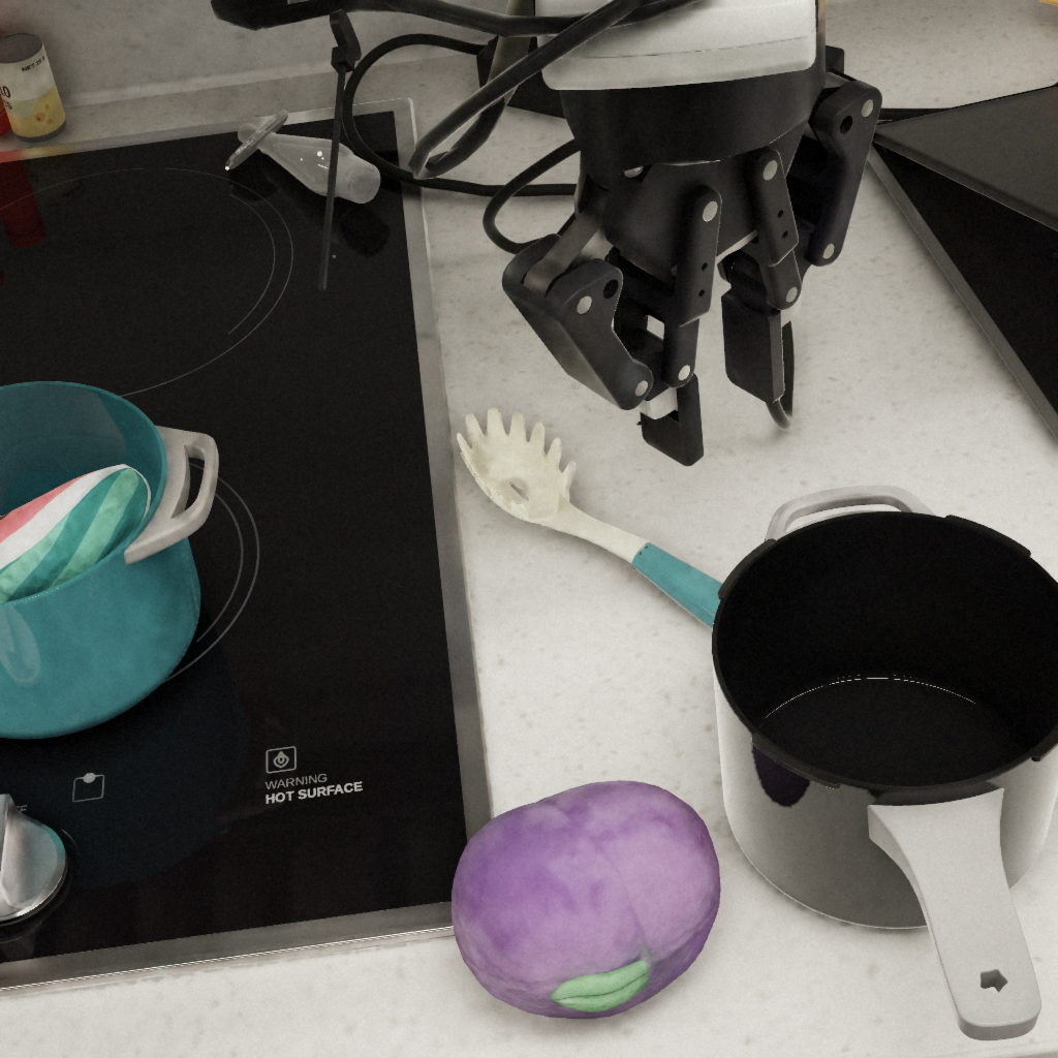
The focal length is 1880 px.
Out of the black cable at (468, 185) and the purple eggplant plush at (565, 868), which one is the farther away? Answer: The black cable
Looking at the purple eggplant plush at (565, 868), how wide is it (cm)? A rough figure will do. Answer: ~8 cm
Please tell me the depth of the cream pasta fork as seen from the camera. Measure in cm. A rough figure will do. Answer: ~69 cm
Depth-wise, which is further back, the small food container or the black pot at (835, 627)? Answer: The small food container
